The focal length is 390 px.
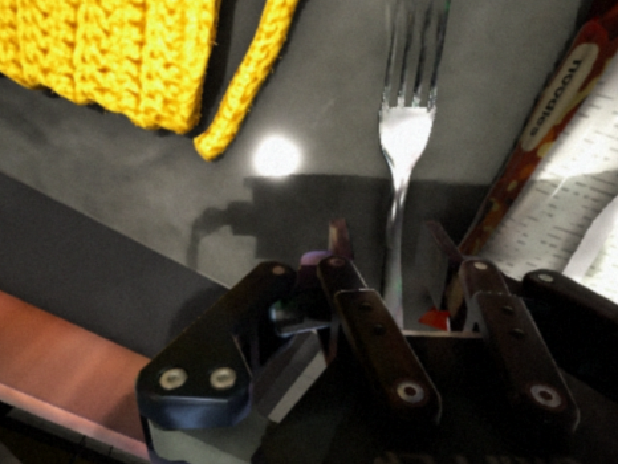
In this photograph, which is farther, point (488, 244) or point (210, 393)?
point (488, 244)

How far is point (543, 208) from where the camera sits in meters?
0.154

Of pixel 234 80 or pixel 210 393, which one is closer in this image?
pixel 210 393

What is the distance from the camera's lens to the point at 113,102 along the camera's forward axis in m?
0.160

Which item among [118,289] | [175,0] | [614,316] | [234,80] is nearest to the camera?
[614,316]

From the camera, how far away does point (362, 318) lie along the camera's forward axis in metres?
0.093

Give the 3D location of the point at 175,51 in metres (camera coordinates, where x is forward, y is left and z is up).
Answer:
(0.149, 0.051, 0.069)

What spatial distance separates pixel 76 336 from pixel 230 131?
322mm

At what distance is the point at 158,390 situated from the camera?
77 mm

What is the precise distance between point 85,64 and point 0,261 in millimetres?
308

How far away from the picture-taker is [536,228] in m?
0.159

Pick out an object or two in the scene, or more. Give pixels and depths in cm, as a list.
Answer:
- silver fork (402, 127): 17.8 cm

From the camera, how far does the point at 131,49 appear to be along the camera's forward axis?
150mm

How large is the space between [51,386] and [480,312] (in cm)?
37.2

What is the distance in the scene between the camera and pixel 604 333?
10.4 centimetres

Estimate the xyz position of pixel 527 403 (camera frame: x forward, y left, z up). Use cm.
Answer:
(7.2, -4.0, -3.2)

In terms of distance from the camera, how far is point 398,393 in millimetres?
73

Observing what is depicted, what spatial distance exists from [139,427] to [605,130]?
1.285 feet
